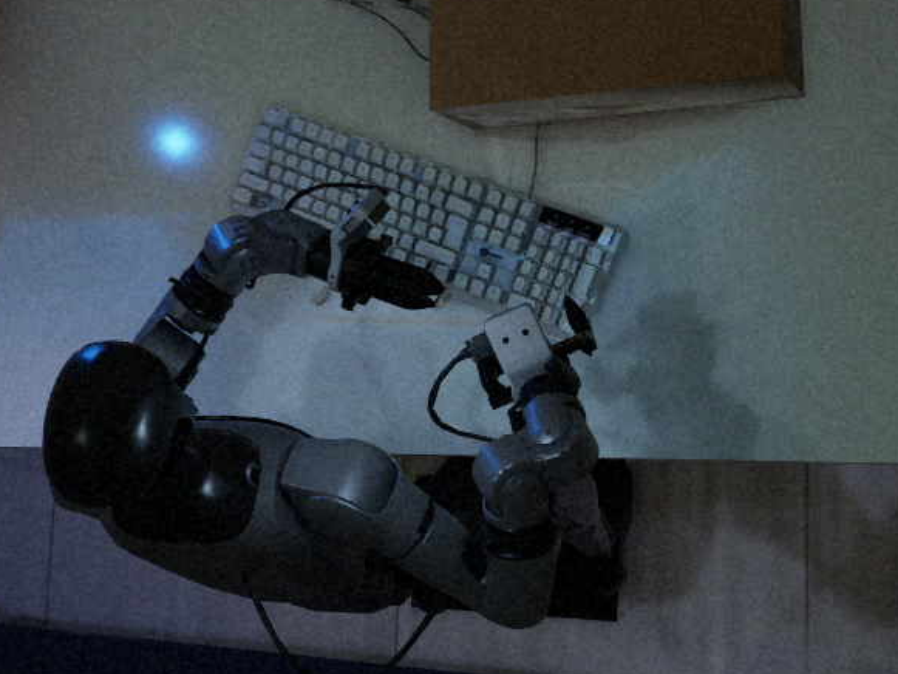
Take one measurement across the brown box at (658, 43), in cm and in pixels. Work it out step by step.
Physical size ≈ 37.2 cm
Opposite edges: (429, 64), (802, 30)
Apparent size = sqrt((802 - 429)^2 + (64 - 30)^2) = 375 px
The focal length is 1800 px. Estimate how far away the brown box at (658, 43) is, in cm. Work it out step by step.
Distance from the camera = focal length * physical size / apparent size = 1800 * 37.2 / 375 = 178.6 cm
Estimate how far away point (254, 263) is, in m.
1.859
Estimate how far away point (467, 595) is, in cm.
167.0
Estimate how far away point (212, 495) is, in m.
1.627
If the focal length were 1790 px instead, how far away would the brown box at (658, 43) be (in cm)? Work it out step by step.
Distance from the camera = focal length * physical size / apparent size = 1790 * 37.2 / 375 = 177.6 cm
